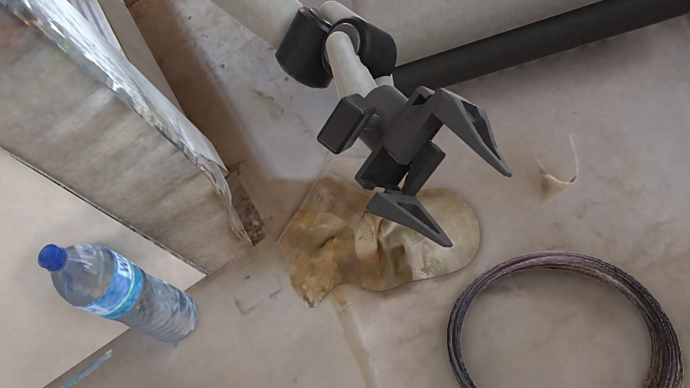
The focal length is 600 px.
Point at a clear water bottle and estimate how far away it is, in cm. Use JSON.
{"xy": [170, 320], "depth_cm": 96.0}
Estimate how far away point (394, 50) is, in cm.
57.7
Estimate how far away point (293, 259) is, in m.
1.005
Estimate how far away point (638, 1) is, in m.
0.832
